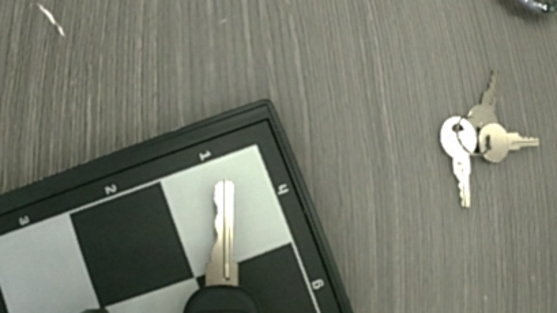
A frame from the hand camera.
the silver keys @ (463, 140) side-to-side offset from the fingertips: 10.9 centimetres right
L/R offset from the gripper to the spot at (380, 202): 6.8 centimetres right
the black headed key @ (217, 309) z-depth: 13.7 centimetres
